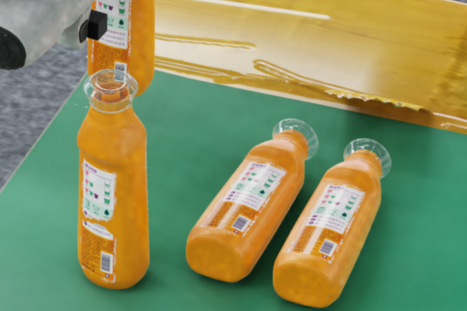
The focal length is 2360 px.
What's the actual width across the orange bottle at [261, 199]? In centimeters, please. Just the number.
9

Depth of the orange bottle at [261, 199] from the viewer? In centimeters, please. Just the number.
293

